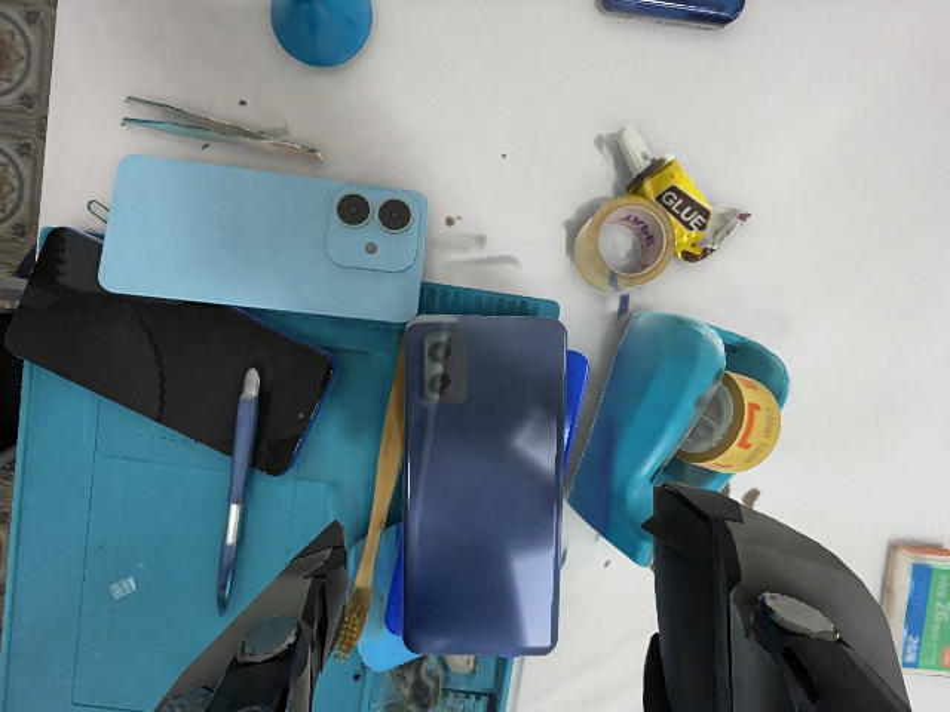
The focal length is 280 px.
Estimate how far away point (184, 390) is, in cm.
14.9
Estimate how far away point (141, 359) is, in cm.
14.7
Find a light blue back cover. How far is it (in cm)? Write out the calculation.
Position in the image: (266, 261)
Edges: (106, 221), (423, 256)
Apparent size = √((423 - 106)² + (256 - 221)²) = 319 px
Real size ≈ 16.5 cm
Distance from the camera = focal length · real size / apparent size = 280 · 16.5 / 319 = 14.5 cm
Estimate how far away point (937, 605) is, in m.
0.157
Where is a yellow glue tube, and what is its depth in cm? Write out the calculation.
Position in the image: (695, 235)
Edges: (645, 167), (722, 243)
Apparent size = √((722 - 645)² + (243 - 167)²) = 108 px
Real size ≈ 5.9 cm
Distance from the camera = focal length · real size / apparent size = 280 · 5.9 / 108 = 15.3 cm
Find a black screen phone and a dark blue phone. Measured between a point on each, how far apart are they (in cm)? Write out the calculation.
Black screen phone: pixel (204, 373), depth ≈ 14.8 cm
Dark blue phone: pixel (466, 386), depth ≈ 12.7 cm
Difference across the image ≈ 14.2 cm
Depth difference = 14.8 - 12.7 = 2.1 cm
Distance = √(difference across the image² + depth difference²) = √(14.2² + 2.1²) = 14.4 cm
